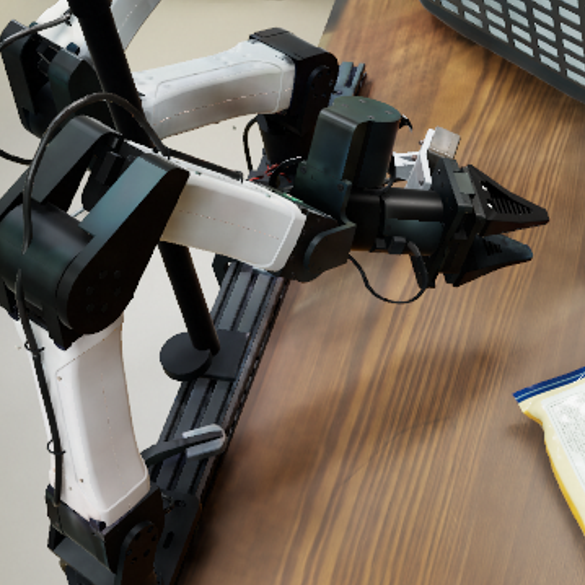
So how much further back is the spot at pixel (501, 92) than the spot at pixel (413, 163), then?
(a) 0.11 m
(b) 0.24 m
b
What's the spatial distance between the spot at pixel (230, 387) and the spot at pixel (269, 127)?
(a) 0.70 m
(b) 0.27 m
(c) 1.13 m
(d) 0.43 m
b
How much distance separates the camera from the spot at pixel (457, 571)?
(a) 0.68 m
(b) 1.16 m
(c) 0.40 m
b
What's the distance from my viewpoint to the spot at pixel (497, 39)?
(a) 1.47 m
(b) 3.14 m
a
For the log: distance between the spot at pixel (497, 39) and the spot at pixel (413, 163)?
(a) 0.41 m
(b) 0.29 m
b
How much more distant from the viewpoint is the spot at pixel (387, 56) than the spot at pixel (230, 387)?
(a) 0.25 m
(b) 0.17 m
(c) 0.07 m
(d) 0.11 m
a
